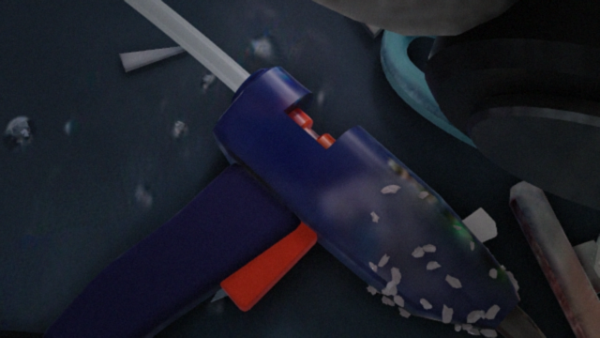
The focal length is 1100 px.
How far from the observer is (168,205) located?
33.9cm

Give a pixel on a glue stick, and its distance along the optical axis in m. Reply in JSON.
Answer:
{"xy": [213, 59], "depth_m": 0.337}

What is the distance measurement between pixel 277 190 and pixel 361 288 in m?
0.041

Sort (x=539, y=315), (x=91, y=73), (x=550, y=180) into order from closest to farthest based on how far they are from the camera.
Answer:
1. (x=550, y=180)
2. (x=539, y=315)
3. (x=91, y=73)

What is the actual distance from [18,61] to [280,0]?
8.8 centimetres

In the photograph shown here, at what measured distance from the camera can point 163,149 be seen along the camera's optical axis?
1.132ft

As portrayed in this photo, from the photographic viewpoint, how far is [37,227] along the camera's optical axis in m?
0.336

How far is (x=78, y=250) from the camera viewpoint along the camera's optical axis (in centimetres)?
33.4

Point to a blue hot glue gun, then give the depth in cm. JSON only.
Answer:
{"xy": [322, 191], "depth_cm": 31.6}

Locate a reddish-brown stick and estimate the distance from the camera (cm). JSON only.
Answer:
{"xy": [580, 312], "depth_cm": 32.1}

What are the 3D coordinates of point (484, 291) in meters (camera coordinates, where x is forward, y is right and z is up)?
(0.309, 0.052, -0.034)

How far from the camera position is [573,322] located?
1.057 feet

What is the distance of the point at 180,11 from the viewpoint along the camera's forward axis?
0.361m

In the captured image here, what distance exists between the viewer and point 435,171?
0.344m

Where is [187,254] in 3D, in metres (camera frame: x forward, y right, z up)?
(0.316, -0.033, -0.025)

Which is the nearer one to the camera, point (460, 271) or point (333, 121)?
point (460, 271)

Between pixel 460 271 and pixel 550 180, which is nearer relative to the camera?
pixel 550 180

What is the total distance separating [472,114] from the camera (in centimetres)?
16.6

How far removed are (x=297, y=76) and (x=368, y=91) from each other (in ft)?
0.077

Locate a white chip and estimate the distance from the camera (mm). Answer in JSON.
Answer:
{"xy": [480, 225], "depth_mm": 319}

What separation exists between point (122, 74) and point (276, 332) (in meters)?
0.097
